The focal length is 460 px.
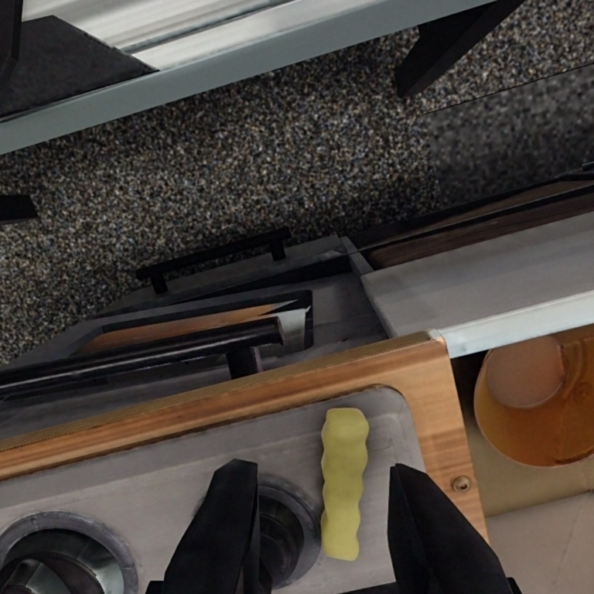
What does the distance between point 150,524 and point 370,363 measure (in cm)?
10.4

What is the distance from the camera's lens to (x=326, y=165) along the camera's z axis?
0.66 metres

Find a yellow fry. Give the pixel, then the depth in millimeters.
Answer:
(345, 447), 150 millimeters

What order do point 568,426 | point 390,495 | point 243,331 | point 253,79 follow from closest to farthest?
point 390,495, point 243,331, point 568,426, point 253,79

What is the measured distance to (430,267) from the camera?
277 mm

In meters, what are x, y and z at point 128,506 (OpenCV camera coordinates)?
(-0.064, 0.079, 0.172)

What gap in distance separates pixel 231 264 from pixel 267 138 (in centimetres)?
19.0

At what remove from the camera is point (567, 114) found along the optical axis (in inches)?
25.08

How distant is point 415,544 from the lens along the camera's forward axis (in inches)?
3.92

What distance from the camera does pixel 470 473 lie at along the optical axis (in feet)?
0.58

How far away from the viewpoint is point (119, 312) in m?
0.54

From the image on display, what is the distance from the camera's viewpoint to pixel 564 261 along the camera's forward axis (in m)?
0.21

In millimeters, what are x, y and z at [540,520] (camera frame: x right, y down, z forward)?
(147, 135, 276)

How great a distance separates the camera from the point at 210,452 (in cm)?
16.8

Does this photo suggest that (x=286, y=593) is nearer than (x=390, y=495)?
No

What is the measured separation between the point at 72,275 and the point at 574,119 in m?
0.77

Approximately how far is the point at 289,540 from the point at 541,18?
0.72 metres

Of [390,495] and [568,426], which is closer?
[390,495]
